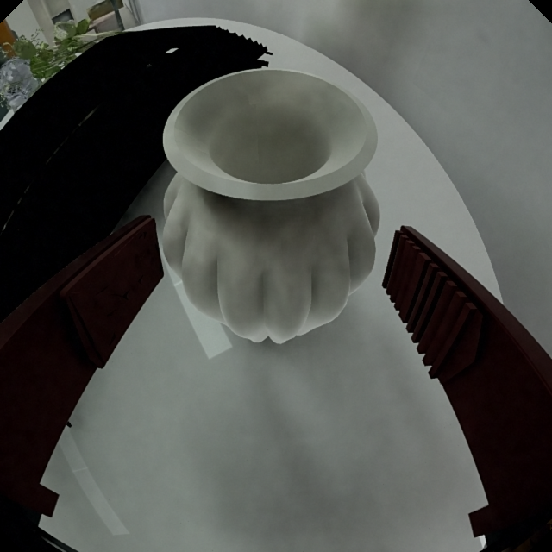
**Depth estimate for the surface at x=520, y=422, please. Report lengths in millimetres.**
Looks like 22 millimetres.

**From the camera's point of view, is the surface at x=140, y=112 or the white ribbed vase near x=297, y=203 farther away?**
The more distant is the surface at x=140, y=112.

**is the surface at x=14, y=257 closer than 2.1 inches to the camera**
no

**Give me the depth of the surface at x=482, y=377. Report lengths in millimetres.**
The camera is 34 millimetres from the surface at x=482, y=377.

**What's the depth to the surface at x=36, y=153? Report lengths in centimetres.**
9.2 centimetres or so.

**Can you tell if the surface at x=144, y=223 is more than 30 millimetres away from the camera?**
yes

